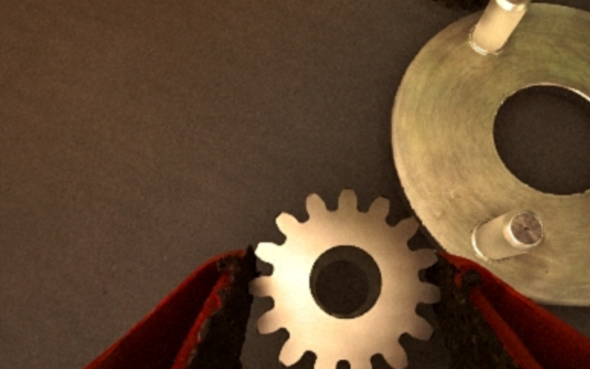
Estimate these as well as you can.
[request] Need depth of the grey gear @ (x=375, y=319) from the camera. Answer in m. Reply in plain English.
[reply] Depth: 0.072 m.
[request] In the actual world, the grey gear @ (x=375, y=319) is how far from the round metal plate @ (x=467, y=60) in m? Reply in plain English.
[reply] Estimated: 0.134 m.
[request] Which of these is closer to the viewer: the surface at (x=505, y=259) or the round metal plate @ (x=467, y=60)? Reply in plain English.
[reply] Going with the surface at (x=505, y=259).
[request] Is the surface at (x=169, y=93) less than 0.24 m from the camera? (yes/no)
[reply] yes
